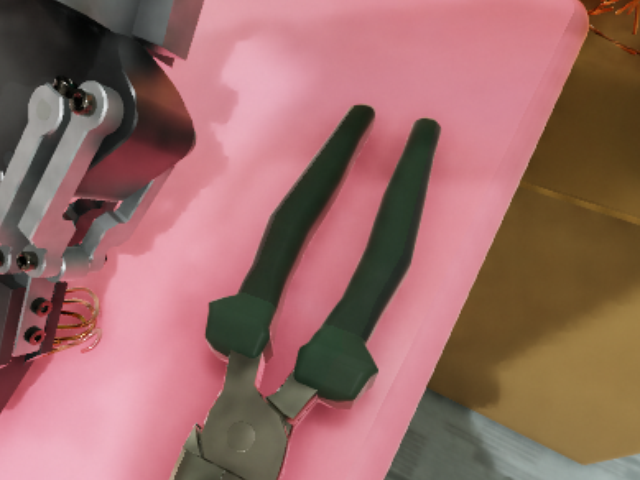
**does the camera sit more than 10cm from the point at x=426, y=140
True or false?**
true

**Tell me how far it is between the bent copper wire at x=83, y=336 and the point at x=245, y=350. I need it in cm. Leave out the unit.**
7

**The bent copper wire at x=83, y=336 — depth? I need it in cm. Leave out the unit.**
16

**Report the point-to-point distance between the point at x=387, y=214 and the point at x=593, y=22. I need it in cm. Leave out the unit.**
22

**Tell me the distance between the camera and the point at x=604, y=60. I need it in cm. Leave out the unit.**
29

**Camera distance of the point at x=40, y=17? I need it in cm. Leave out the unit.**
10

**Distance of the point at x=97, y=56 from the lens? I need it in cm. Leave out the unit.**
10

**Which sits further from the lens, the point at x=245, y=350 or the point at x=387, y=214?**
point at x=387, y=214

